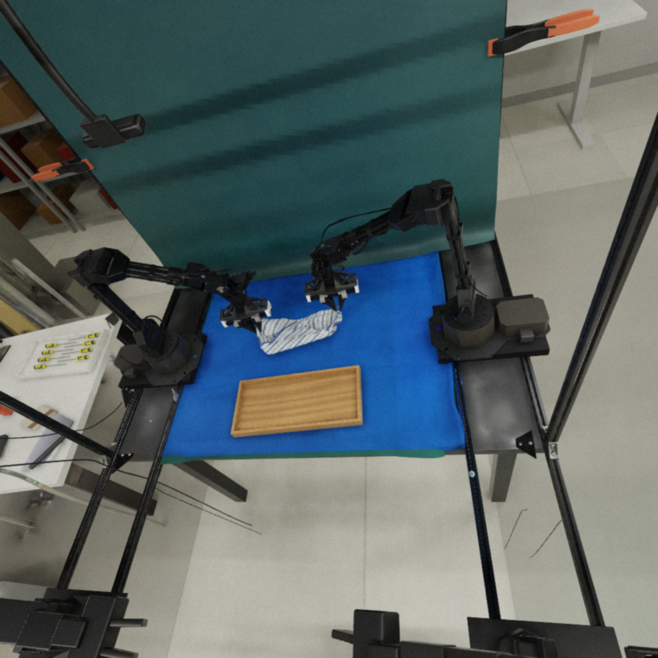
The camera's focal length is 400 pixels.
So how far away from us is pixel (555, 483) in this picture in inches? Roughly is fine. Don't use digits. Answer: thirty-three inches
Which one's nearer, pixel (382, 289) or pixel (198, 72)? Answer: pixel (198, 72)
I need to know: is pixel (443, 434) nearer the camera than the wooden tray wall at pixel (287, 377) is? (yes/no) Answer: yes
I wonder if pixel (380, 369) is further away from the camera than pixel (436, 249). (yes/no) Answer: no
